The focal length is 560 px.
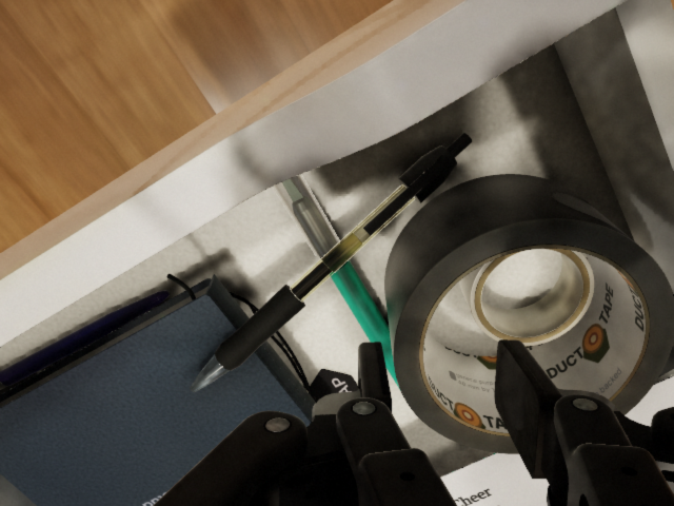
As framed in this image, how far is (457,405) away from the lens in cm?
21.7

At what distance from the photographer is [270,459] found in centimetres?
10.5

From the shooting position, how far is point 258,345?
0.697ft

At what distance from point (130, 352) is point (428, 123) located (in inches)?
5.76

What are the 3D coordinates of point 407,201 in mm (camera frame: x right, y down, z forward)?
(26, -19, 204)

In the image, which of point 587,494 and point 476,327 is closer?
point 587,494

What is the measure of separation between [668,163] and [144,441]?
22.1 cm

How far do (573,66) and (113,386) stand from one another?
0.697 ft

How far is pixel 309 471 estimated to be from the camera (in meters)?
0.112

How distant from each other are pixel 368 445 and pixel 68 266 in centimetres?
10.0

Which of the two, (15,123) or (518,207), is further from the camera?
(15,123)

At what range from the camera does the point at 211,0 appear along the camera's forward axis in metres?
0.646

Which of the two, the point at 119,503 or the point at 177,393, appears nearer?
the point at 177,393

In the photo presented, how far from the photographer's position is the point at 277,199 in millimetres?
225

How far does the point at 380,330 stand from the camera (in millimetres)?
238

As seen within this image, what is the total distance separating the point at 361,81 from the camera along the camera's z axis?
117 mm

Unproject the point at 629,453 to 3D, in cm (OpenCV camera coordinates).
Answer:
(5.0, 3.4, 9.5)

